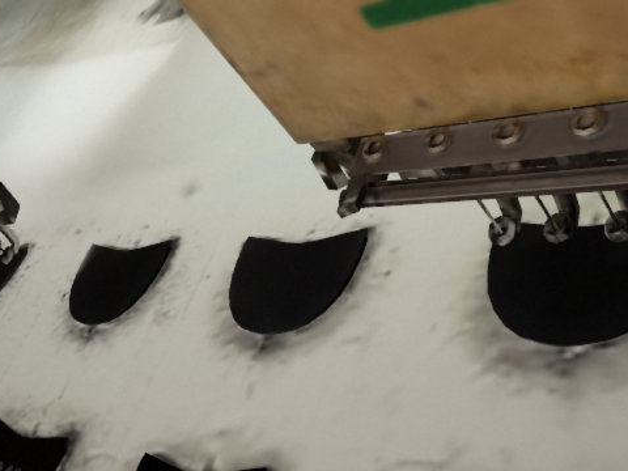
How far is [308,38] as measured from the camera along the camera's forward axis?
16.4cm

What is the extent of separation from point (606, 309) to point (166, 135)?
0.25m

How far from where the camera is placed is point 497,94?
0.517 ft

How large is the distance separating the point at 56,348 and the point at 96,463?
7.2cm

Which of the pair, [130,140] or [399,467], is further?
[130,140]

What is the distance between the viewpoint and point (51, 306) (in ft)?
1.23

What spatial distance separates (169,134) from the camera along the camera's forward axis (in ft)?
1.35

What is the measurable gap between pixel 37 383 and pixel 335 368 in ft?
0.47

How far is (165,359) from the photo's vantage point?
1.019 ft

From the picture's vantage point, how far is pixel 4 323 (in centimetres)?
39.0

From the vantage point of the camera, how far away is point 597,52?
141mm

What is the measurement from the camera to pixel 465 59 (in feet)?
0.50

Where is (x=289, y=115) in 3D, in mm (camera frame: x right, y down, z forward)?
(-5, -25, 186)

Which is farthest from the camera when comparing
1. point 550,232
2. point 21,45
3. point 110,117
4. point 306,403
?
point 21,45

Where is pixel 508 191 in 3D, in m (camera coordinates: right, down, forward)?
(0.035, -0.008, 0.161)

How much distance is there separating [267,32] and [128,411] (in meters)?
0.18

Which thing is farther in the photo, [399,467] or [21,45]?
[21,45]

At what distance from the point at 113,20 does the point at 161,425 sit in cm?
32.9

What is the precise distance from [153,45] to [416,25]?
35.8 cm

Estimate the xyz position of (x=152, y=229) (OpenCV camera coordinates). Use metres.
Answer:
(-0.068, -0.002, 0.368)

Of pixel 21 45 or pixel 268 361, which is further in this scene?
pixel 21 45

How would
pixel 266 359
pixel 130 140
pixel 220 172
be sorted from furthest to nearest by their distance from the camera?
1. pixel 130 140
2. pixel 220 172
3. pixel 266 359

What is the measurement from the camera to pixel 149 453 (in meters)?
0.28
